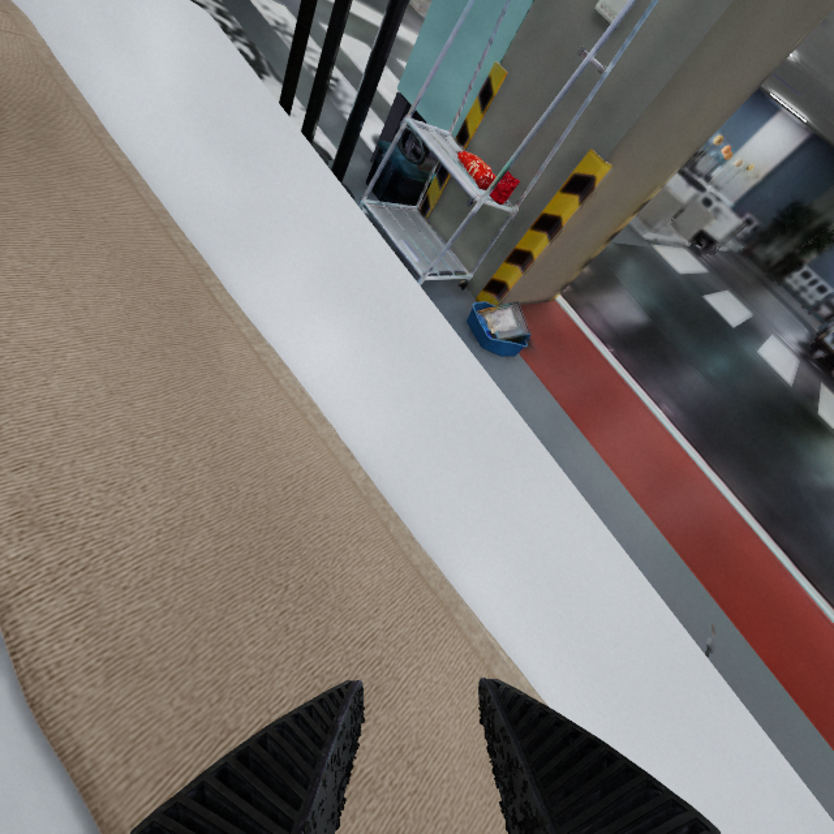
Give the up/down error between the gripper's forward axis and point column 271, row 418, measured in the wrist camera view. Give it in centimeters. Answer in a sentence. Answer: The gripper's vertical error to point column 271, row 418, expressed in its own frame, is 5.7 cm up.
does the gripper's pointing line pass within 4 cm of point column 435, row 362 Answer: no
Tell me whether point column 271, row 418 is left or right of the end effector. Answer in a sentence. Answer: Relative to the end effector, point column 271, row 418 falls on the left.
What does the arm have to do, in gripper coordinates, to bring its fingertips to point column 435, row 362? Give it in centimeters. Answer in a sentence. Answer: In gripper coordinates, the offset from the fingertips to point column 435, row 362 is 1.5 cm right, 9.1 cm up and 25.3 cm forward.
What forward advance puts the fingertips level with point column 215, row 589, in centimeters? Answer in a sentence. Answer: The approach-axis offset between the TCP and point column 215, row 589 is 6.7 cm.
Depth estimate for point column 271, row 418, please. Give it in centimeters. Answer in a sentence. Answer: Seen from the camera, point column 271, row 418 lies at a depth of 23.8 cm.
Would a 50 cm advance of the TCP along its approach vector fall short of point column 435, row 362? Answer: no
